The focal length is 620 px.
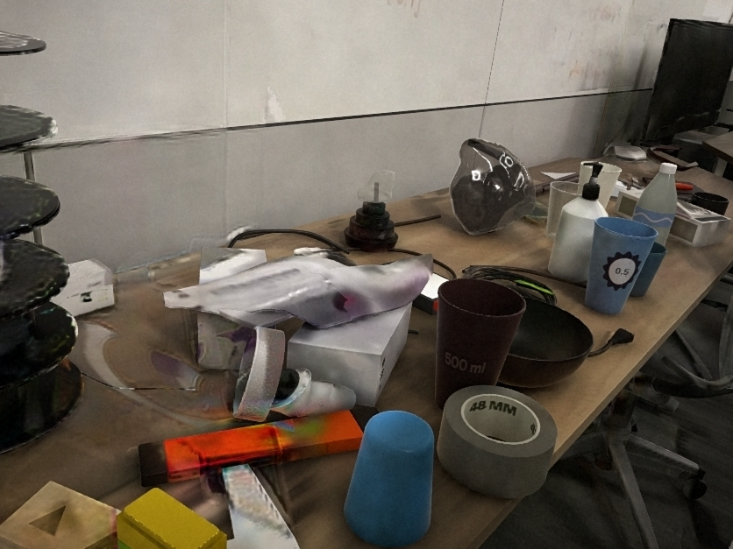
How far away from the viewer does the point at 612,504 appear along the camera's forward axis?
1592 mm

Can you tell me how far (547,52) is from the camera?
170.4cm

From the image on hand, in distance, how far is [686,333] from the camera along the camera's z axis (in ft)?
4.485

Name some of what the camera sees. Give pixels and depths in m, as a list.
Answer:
- blue cup (396,495): 0.484 m
- toy bricks (195,540): 0.370 m
- white plastic bag (326,287): 0.738 m

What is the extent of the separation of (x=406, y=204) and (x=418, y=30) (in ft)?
1.164

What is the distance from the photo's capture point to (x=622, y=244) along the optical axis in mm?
892

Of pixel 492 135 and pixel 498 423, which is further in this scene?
pixel 492 135

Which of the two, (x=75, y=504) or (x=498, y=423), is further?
(x=498, y=423)

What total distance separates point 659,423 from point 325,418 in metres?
1.672

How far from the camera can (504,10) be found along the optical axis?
1.471 meters

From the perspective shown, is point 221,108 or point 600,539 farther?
point 600,539

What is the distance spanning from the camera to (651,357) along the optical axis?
4.149 feet

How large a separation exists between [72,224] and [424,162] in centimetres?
81.7

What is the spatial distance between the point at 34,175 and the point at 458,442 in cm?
60.9

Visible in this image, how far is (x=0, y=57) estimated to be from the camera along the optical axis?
709mm

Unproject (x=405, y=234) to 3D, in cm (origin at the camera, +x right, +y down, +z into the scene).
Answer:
(7.4, -7.7, 119.3)

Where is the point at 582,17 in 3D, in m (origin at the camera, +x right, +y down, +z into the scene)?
(0.617, -0.733, 1.794)

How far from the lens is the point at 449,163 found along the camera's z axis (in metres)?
1.515
